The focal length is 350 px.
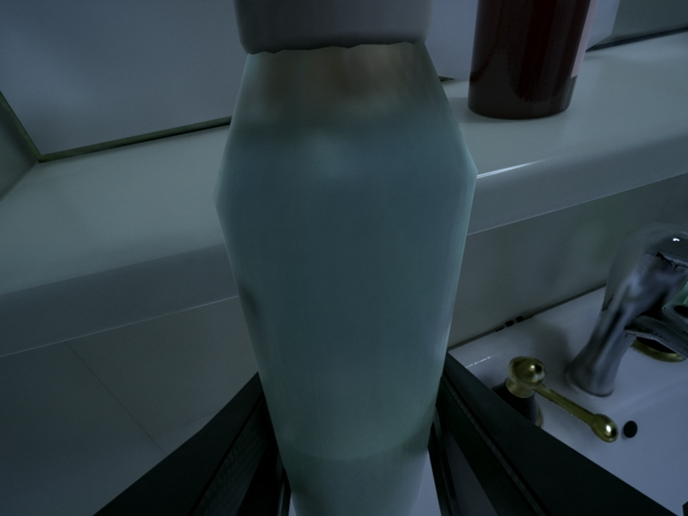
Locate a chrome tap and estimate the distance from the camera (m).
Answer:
(658, 254), 0.279 m

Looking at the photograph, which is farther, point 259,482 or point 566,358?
point 566,358

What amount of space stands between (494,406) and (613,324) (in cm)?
36.2

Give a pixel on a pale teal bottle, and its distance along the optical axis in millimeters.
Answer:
(390,164), 41 millimeters

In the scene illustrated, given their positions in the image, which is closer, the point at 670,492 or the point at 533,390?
the point at 533,390

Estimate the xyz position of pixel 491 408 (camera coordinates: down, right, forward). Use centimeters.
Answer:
(2.7, 2.7, 6.3)

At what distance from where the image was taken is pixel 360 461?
68mm

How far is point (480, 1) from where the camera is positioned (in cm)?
13.7

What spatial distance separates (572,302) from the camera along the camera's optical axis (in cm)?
44.6

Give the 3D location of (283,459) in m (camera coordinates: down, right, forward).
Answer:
(0.044, -0.013, 0.077)

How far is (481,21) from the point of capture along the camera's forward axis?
138mm

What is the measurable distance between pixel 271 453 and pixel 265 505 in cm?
1.0

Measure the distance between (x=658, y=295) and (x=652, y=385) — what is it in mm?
177

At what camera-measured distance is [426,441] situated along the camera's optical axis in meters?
0.083

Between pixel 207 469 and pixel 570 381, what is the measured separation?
1.529 feet

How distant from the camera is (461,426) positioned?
64 mm

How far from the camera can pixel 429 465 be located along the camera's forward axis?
0.356 meters

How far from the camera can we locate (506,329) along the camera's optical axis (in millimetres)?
421

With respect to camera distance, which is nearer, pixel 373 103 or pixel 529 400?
pixel 373 103
